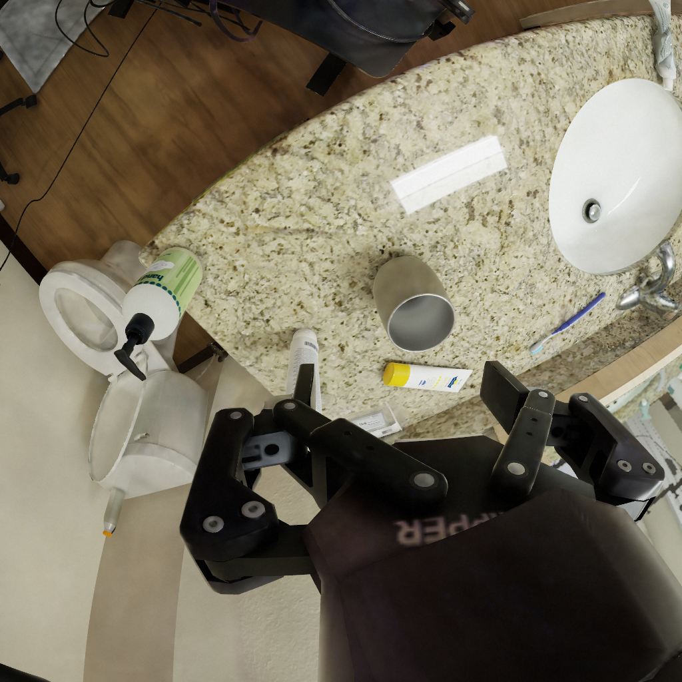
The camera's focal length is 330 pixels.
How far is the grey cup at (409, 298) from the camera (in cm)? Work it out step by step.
Actual span: about 11.8 cm
Endpoints: (390, 260), (434, 347)
Apparent span = sqrt((434 - 390)^2 + (347 - 260)^2) = 97 px
Distance = focal length * actual span / apparent span = 330 * 11.8 / 97 = 40.1 cm
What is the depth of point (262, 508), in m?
0.07
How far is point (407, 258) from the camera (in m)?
0.39
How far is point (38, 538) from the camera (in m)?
0.68
